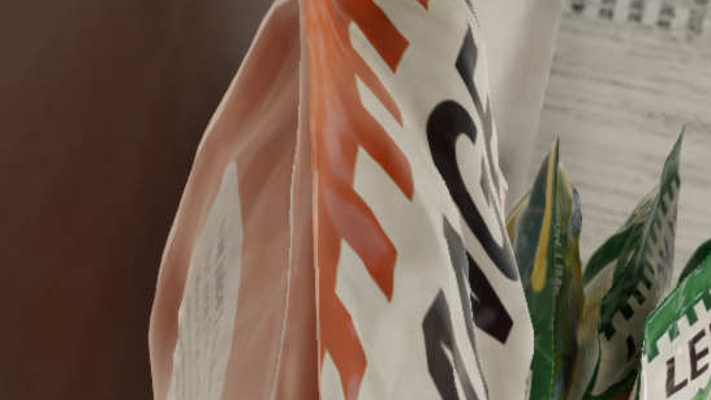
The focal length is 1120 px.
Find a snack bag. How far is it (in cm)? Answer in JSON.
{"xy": [341, 297], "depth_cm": 6.3}
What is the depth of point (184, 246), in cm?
10.6
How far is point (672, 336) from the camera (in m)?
0.361
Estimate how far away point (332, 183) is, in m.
0.069
